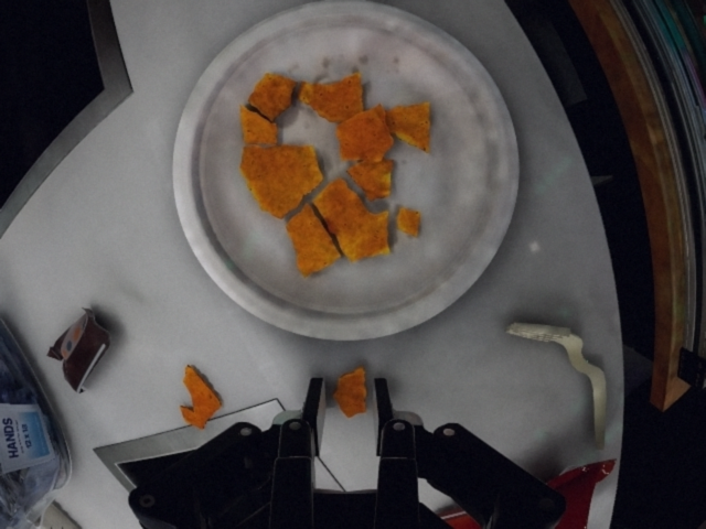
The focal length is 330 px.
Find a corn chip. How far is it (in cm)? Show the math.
Pixel: (373, 139)
Opposite edges: (339, 143), (389, 129)
Span in the image = √((389 - 339)² + (143 - 129)²) = 52 px
Physical span ≈ 2.2 cm
Distance from the camera = focal length · physical span / span in the image = 330 · 2.2 / 52 = 14.0 cm
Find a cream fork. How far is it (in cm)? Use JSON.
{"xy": [556, 332], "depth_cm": 13.7}
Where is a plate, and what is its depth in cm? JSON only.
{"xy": [345, 302], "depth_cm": 13.9}
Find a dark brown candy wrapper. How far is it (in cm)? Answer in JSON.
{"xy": [75, 351], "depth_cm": 14.3}
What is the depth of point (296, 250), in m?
0.139
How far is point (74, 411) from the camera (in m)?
0.168
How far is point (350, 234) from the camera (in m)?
0.139
